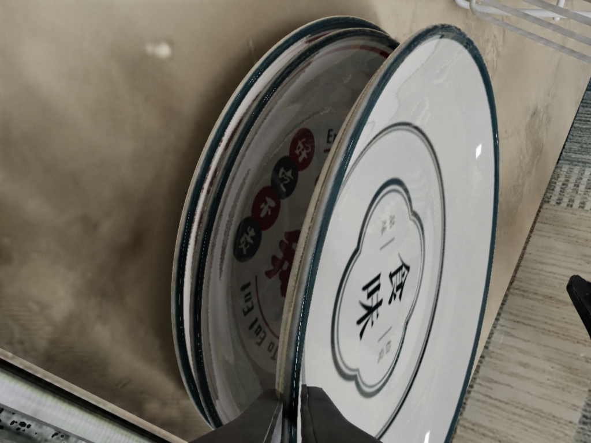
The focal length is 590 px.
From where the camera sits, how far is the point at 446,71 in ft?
0.742

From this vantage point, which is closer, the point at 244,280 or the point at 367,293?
the point at 367,293

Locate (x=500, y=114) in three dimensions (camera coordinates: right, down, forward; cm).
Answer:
(17.5, -9.1, 50.5)

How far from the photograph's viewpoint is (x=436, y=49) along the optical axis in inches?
7.97

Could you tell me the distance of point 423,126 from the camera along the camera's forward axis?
0.240 meters

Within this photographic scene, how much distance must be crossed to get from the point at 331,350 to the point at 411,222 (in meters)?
0.076

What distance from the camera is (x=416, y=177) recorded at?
0.817ft

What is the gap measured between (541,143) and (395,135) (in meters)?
0.471

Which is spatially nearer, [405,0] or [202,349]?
[202,349]

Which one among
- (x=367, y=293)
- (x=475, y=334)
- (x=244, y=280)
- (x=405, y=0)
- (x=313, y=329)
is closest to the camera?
(x=313, y=329)

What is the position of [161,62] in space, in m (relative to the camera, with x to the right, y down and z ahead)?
(-0.046, -0.055, 0.206)

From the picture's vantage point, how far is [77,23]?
177 mm

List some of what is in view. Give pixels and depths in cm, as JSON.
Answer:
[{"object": "white dish rack", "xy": [494, 5], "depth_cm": 31.7}]

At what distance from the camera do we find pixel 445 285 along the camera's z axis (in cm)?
29.6

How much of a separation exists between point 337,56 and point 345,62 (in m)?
0.010

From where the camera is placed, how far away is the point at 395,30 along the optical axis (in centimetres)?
33.2

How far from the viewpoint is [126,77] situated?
196 millimetres

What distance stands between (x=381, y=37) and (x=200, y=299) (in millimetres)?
140
